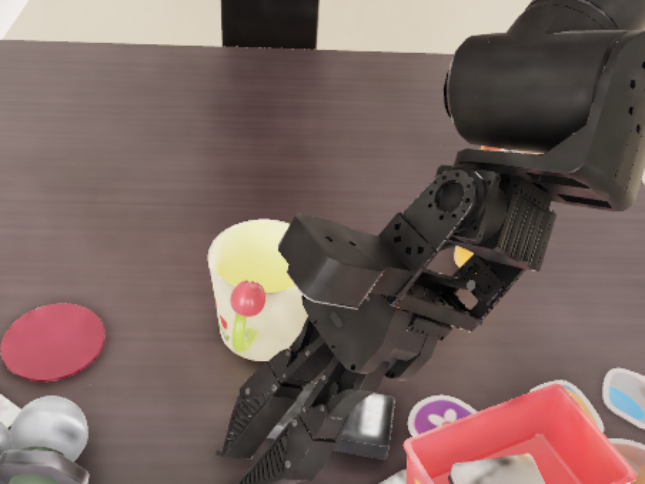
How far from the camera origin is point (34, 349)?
65.7 cm

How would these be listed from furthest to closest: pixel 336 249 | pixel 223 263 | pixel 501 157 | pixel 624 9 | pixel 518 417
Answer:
pixel 223 263, pixel 518 417, pixel 624 9, pixel 501 157, pixel 336 249

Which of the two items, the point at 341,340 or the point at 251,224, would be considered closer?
the point at 341,340

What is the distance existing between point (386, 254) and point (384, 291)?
0.022 metres

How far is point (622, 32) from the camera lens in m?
0.436

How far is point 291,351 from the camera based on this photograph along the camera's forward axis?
536 millimetres

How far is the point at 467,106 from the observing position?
48.7cm

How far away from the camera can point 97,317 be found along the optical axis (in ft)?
2.260

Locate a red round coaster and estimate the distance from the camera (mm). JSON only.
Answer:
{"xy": [67, 330], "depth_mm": 675}

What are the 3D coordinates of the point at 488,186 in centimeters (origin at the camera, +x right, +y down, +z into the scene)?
(9.8, -3.3, 44.3)

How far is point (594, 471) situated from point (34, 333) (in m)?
0.485

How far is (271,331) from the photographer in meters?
0.635

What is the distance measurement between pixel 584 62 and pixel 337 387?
0.841ft

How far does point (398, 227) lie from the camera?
465mm

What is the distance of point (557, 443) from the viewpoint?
60.9 cm

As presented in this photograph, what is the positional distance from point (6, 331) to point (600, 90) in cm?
53.3

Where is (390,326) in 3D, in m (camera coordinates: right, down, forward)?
(0.042, 0.052, 0.464)

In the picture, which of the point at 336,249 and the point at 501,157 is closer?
the point at 336,249
